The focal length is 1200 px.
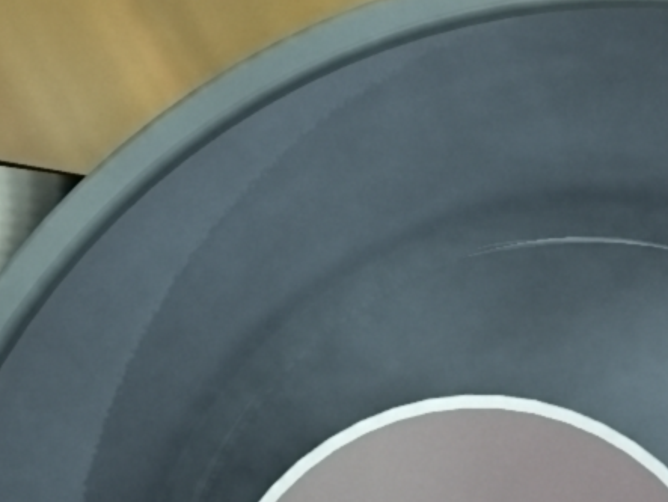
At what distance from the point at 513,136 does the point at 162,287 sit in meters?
0.04

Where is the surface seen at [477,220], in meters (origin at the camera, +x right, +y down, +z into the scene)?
(0.018, -0.004, 0.154)

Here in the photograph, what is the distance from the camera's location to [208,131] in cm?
10.4

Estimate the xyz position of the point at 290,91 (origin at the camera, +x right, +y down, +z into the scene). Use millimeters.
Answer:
(-4, -14, 105)

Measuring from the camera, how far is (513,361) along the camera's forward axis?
6.00 inches

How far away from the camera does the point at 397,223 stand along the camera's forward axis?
148 mm

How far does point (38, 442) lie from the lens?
0.12 metres

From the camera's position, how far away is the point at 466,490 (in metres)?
0.11

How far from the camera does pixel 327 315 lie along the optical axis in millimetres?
156

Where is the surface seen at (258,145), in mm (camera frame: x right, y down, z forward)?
(-7, -9, 111)

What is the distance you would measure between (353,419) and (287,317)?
0.02m

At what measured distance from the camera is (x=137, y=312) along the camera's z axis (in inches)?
4.72

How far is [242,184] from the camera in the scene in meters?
0.12

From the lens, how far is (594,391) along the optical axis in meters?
0.15
